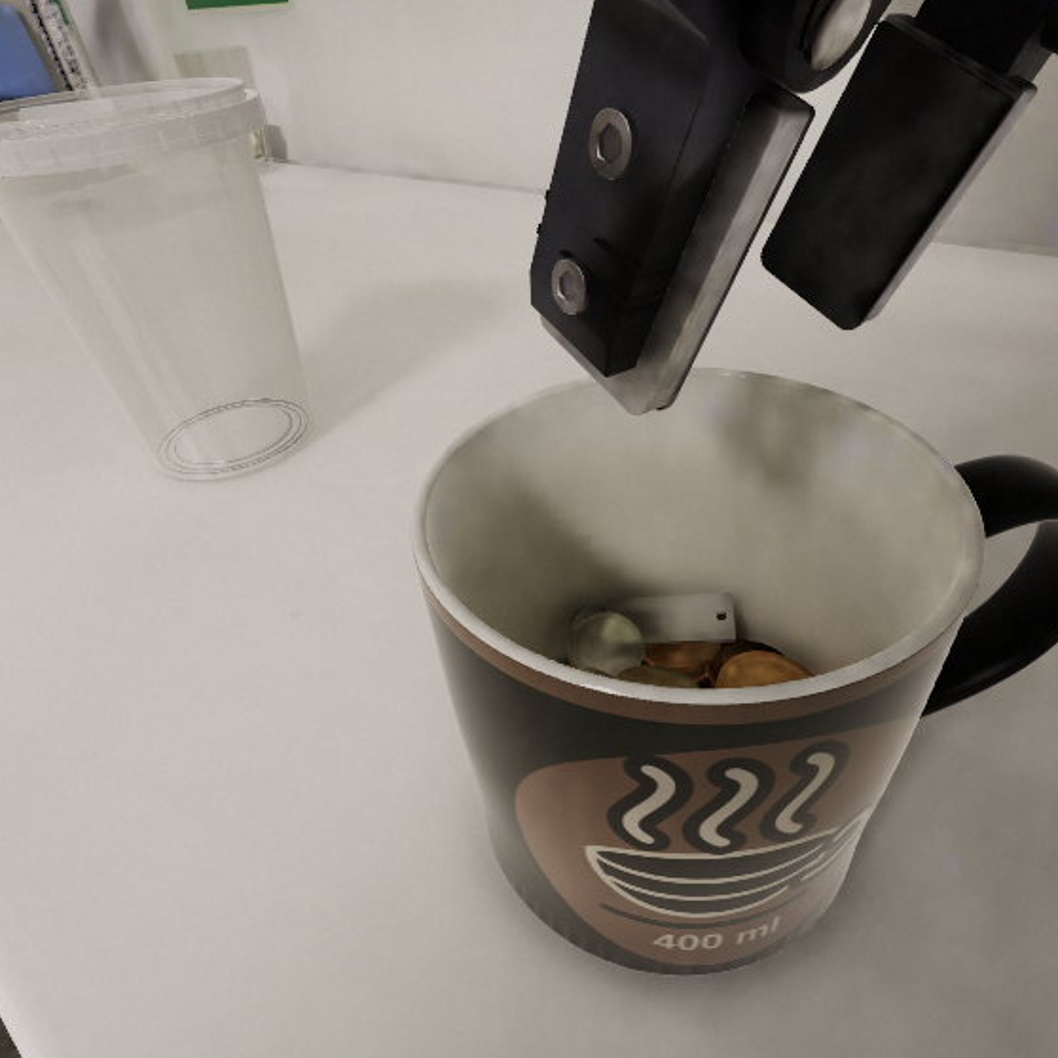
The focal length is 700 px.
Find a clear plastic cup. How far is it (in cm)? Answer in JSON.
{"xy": [110, 256], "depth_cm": 23.1}
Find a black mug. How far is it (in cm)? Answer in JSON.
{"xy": [770, 488], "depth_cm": 15.4}
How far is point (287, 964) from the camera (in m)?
0.15
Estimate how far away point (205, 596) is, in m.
0.24
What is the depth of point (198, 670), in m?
0.21
